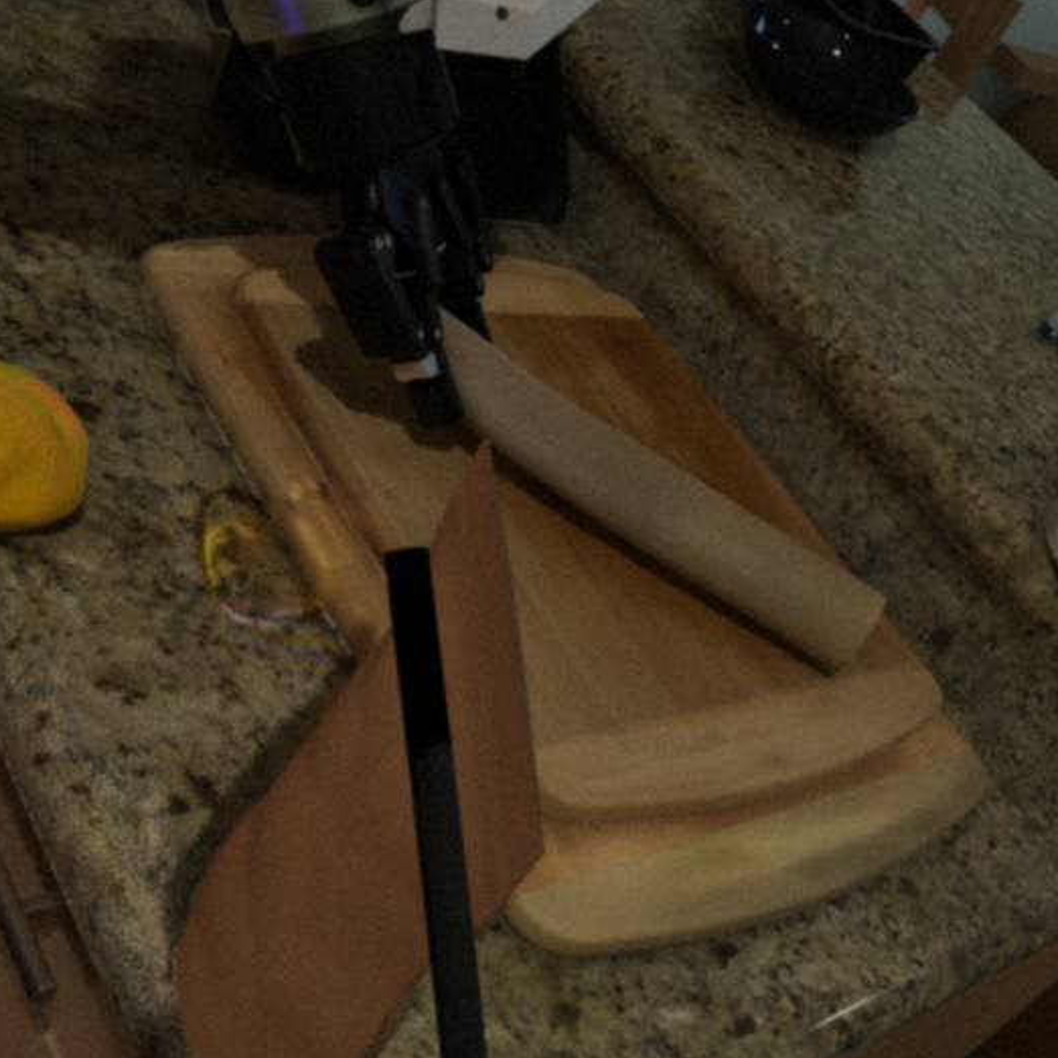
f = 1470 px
Query: Tell me the width of the light tan cylinder at x=637, y=495 in the real world.
Result: Around 4.6 cm, I'd say.
Query: Give the depth of the light tan cylinder at x=637, y=495 relative to the camera.
Result: Depth: 69.7 cm.
Query: How long does the light tan cylinder at x=637, y=495 measure from end to end?
Result: Probably 23.3 cm.
